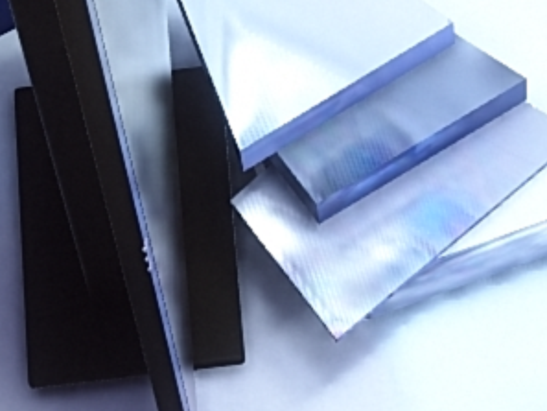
> What's the depth of the point at [269, 402] in this frame (meters)?
Estimated at 1.97 m.
> What's the depth of the upright monitor near [94, 2] in this frame (meters)?
Estimated at 1.51 m.
> What's the depth of the point at [0, 126] in this frame (meters)?
Estimated at 2.09 m.
> What's the depth of the point at [312, 332] in this frame (meters)?
Estimated at 1.99 m.
